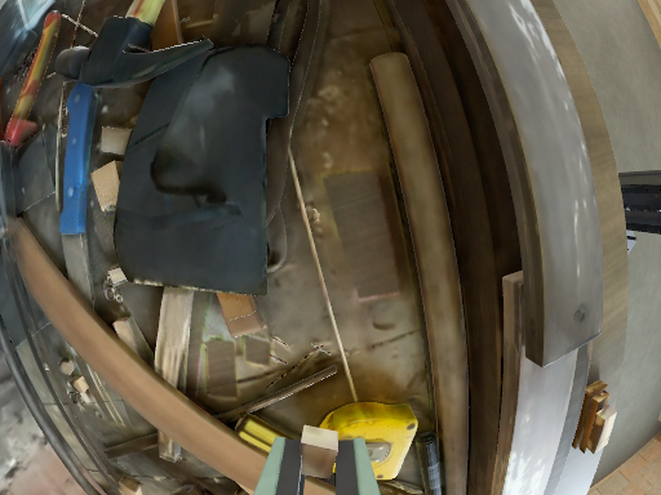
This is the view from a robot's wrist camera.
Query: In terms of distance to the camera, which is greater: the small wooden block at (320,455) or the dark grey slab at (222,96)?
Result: the dark grey slab
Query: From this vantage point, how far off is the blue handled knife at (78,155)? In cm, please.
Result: 15.2 centimeters
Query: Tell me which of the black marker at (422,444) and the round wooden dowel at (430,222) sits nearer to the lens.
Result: the round wooden dowel
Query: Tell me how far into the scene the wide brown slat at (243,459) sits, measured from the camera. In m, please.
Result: 0.169 meters
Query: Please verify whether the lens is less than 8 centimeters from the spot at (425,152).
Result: no
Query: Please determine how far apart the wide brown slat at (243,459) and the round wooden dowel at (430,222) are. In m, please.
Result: 0.197 meters
